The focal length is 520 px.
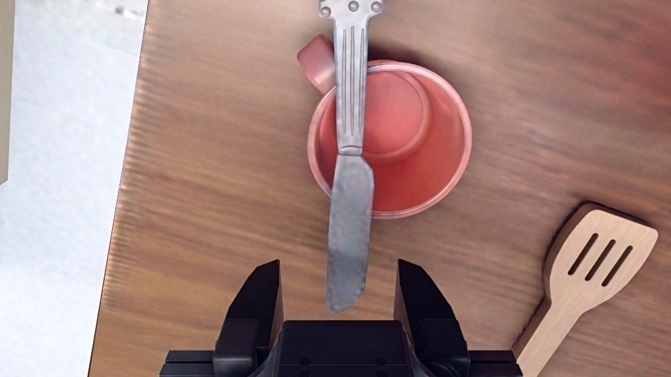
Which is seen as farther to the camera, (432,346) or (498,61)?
(498,61)

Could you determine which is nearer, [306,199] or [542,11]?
[542,11]

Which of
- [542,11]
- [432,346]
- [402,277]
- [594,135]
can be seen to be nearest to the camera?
[432,346]

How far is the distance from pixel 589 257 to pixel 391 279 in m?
0.094

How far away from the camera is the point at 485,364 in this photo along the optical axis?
0.472 ft

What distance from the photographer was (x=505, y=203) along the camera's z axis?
9.53 inches

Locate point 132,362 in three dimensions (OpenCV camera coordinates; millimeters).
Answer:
(-111, 95, 281)

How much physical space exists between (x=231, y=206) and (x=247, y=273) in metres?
0.038

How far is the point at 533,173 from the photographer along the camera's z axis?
0.774 feet

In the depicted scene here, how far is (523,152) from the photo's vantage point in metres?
0.232

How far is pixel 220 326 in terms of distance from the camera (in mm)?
271

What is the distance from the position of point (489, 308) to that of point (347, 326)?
0.175 metres

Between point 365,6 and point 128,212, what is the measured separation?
5.98 inches

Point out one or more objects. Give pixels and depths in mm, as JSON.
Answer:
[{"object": "slotted wooden utensil", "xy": [614, 252], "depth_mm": 242}, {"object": "silver knife", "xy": [342, 258], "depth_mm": 200}]

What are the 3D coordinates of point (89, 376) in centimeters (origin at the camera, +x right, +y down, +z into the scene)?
(-13.6, 10.4, 28.5)

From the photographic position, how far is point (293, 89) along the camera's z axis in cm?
22.0

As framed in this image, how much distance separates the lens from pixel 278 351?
10.6 centimetres

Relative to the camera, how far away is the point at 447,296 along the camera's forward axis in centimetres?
26.4
